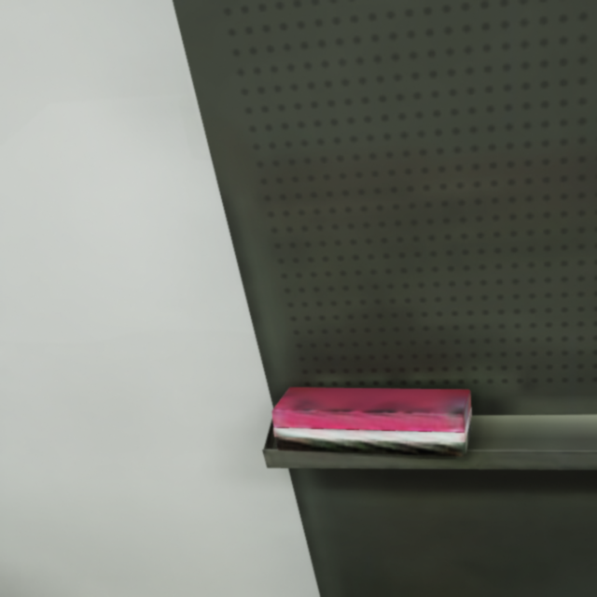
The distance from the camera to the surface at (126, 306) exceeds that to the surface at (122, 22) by 12.7 cm.
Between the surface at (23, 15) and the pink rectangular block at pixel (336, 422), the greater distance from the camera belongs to the pink rectangular block at pixel (336, 422).
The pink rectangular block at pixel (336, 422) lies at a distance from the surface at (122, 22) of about 28.9 cm.
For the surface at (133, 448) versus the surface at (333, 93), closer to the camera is the surface at (333, 93).
